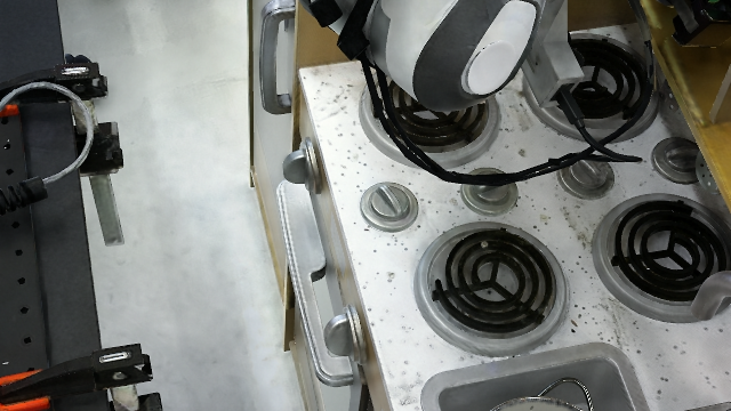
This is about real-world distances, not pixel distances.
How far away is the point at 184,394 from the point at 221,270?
0.194 meters

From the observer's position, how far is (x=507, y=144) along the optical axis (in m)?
1.279

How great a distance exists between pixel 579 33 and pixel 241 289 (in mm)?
676

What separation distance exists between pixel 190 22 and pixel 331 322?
101.6 centimetres

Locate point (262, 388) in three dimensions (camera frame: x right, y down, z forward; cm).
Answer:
(-13.4, 23.8, 174.4)

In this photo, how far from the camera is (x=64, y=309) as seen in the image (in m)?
0.985

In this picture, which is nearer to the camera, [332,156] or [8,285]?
[8,285]

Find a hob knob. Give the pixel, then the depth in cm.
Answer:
(395, 208), 120.6 cm

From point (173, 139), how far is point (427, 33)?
1.177 m

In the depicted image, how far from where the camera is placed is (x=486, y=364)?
1.137m

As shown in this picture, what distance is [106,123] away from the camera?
1126mm

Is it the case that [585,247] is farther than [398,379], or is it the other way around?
[585,247]

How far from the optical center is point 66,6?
6.907 ft

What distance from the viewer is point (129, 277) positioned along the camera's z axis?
1.828m

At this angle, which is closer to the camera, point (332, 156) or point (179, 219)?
point (332, 156)

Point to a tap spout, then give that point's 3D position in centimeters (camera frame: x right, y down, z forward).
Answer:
[701,301], at (25.6, 7.3, 102.4)

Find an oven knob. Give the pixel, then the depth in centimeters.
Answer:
[336,328], 119.5 centimeters

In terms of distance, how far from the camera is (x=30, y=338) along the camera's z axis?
958 millimetres

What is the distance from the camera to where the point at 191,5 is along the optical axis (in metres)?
2.124

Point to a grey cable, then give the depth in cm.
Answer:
(15, 93), 103.0 cm

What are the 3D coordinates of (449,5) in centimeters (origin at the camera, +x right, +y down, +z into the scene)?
(5.2, -12.3, 82.9)
